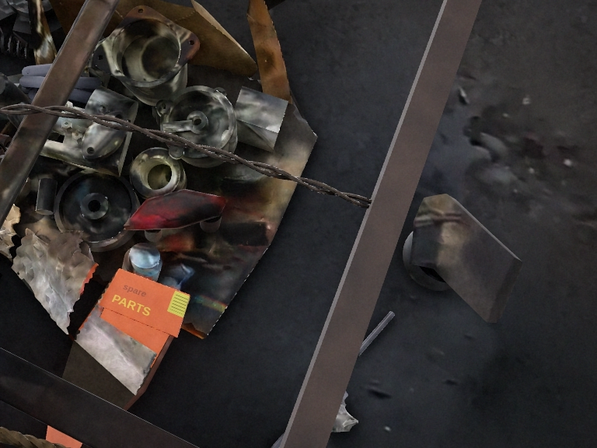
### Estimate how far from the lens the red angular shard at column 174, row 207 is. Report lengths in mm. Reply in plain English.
The image puts the red angular shard at column 174, row 207 at a depth of 646 mm.

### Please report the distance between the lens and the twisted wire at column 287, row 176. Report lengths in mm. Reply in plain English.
The twisted wire at column 287, row 176 lies at roughly 476 mm from the camera.

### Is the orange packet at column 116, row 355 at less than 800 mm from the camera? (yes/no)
yes

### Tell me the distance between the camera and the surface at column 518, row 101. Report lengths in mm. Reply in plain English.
The image puts the surface at column 518, row 101 at a depth of 777 mm.

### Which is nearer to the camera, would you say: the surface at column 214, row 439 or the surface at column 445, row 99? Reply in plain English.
Between the surface at column 214, row 439 and the surface at column 445, row 99, the one closer to the camera is the surface at column 445, row 99.

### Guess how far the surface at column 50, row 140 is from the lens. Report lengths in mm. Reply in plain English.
Looking through the camera, the surface at column 50, row 140 is about 645 mm away.

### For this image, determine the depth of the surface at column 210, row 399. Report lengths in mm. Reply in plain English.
The surface at column 210, row 399 lies at roughly 658 mm from the camera.

